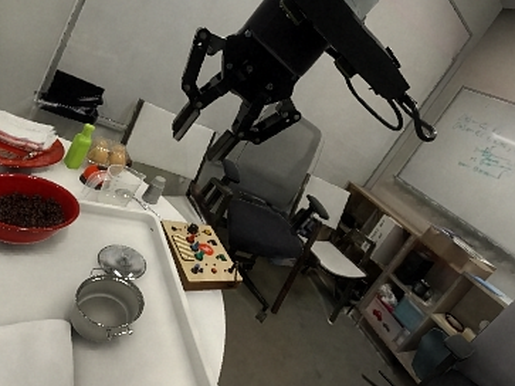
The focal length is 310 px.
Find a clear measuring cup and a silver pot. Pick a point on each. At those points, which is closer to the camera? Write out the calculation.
Clear measuring cup: pixel (117, 190), depth ≈ 70.3 cm
Silver pot: pixel (108, 307), depth ≈ 50.1 cm
Compare the depths: 50.1 < 70.3
Answer: silver pot
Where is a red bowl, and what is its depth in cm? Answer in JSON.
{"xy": [71, 206], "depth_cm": 59.0}
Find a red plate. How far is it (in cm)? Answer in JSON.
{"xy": [43, 161], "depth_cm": 72.1}
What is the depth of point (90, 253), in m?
0.58
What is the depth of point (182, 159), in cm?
172.9
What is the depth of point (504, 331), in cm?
138.5
